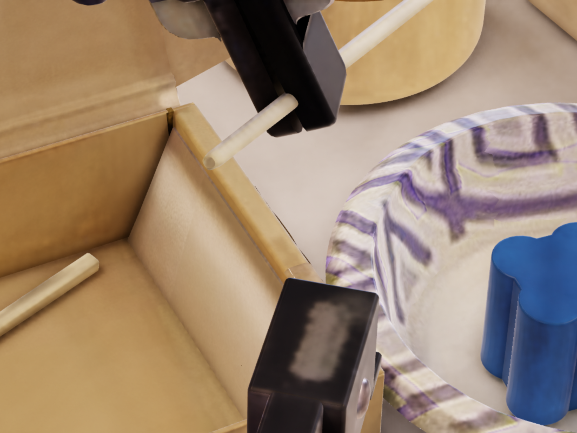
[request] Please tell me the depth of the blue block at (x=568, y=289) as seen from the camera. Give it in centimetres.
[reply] 58.2 cm, roughly.
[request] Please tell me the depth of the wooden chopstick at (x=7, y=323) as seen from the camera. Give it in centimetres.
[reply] 61.7 cm, roughly.
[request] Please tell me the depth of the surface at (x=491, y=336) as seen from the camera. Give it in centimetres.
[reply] 60.5 cm, roughly.
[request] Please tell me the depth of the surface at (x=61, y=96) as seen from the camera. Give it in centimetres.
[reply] 61.9 cm, roughly.
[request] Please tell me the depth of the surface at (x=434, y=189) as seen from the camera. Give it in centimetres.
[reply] 63.3 cm, roughly.
